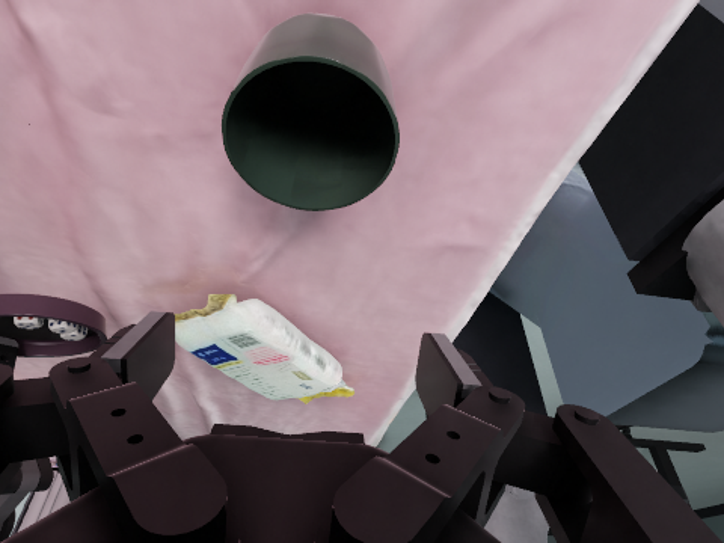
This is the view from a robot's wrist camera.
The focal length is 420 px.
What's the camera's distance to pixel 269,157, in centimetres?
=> 21.2cm.
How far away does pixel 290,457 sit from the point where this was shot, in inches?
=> Around 3.0in.
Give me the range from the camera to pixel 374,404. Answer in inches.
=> Maybe 23.2in.
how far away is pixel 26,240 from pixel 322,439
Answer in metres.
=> It's about 0.368m.
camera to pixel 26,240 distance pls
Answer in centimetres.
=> Its depth is about 32.5cm.
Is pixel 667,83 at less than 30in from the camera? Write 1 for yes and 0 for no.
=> 1
